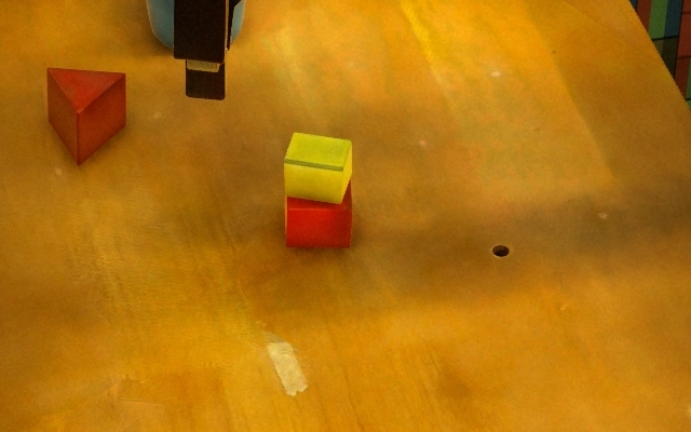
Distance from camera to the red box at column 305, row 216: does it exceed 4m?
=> No
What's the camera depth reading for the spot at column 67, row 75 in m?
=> 1.62m
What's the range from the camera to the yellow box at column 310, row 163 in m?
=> 1.54m
